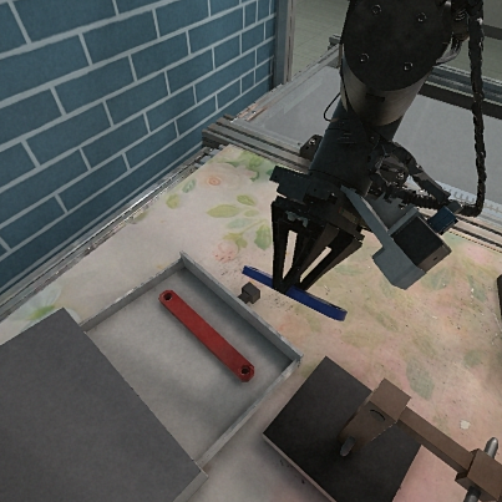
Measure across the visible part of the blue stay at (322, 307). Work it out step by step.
Real size ≈ 5.8 cm
Opposite edges: (287, 290), (344, 317)
Size in pixels = √((344 - 287)² + (317 - 290)²) = 63 px
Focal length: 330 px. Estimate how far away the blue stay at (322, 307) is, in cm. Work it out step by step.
Depth = focal length × real size / size in pixels = 330 × 5.8 / 63 = 30.4 cm
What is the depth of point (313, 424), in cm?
33.7
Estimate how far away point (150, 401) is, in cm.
34.5
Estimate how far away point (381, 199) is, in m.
0.265
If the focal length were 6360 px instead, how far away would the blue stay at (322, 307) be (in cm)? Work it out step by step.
Depth = focal length × real size / size in pixels = 6360 × 5.8 / 63 = 585.5 cm
